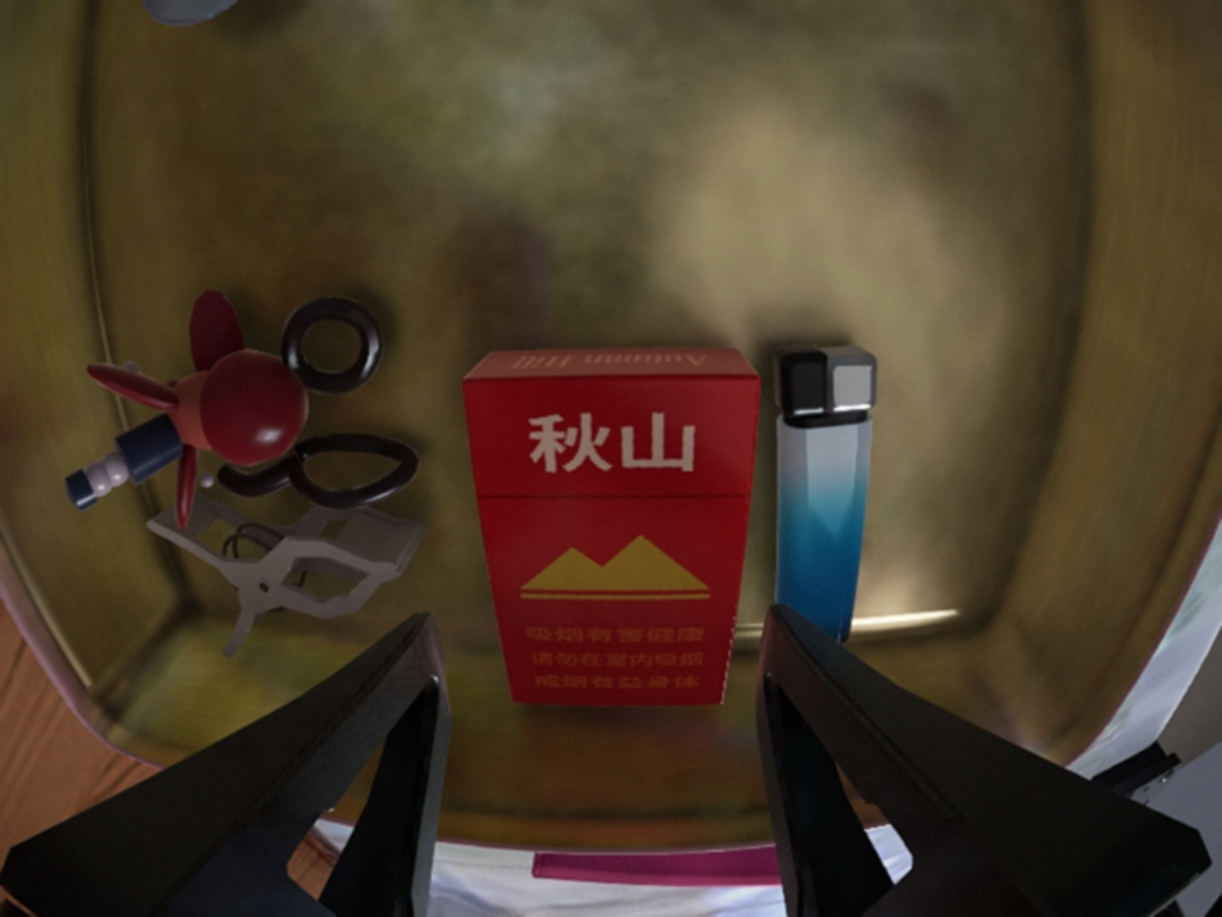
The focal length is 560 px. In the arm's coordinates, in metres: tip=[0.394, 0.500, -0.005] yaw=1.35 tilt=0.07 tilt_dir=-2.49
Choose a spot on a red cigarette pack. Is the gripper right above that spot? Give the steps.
Red cigarette pack: pixel (659, 551)
Spot straight below the gripper: (602, 574)
Offset right in the picture ~ 0.012 m
Offset up in the picture ~ 0.006 m
Picture right, in the arm's axes = (cos(yaw), sin(yaw)) = (cos(1.35), sin(1.35)) = (0.219, 0.976)
Picture up, in the arm's axes = (-sin(yaw), cos(yaw)) = (-0.976, 0.219)
Move = offset right * picture right + offset up * picture up = 0.012 * (0.219, 0.976) + 0.006 * (-0.976, 0.219) = (-0.003, 0.013) m
Target = tip + move = (0.394, 0.500) + (-0.003, 0.013) = (0.391, 0.513) m
Distance to move = sqrt((-0.003)**2 + 0.013**2) = 0.013 m
Lined up (within 0.02 m)? 0.013 < 0.02, so yes
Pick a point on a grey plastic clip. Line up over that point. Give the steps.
Grey plastic clip: pixel (361, 540)
Spot straight below the gripper: (602, 574)
Offset right in the picture ~ -0.061 m
Offset up in the picture ~ 0.001 m
Picture right, in the arm's axes = (cos(yaw), sin(yaw)) = (cos(1.35), sin(1.35)) = (0.219, 0.976)
Picture up, in the arm's axes = (-sin(yaw), cos(yaw)) = (-0.976, 0.219)
Move = offset right * picture right + offset up * picture up = -0.061 * (0.219, 0.976) + 0.001 * (-0.976, 0.219) = (-0.014, -0.059) m
Target = tip + move = (0.394, 0.500) + (-0.014, -0.059) = (0.380, 0.441) m
Distance to move = sqrt((-0.014)**2 + (-0.059)**2) = 0.061 m
Lined up before the move (within 0.02 m)? 0.061 >= 0.02, so no
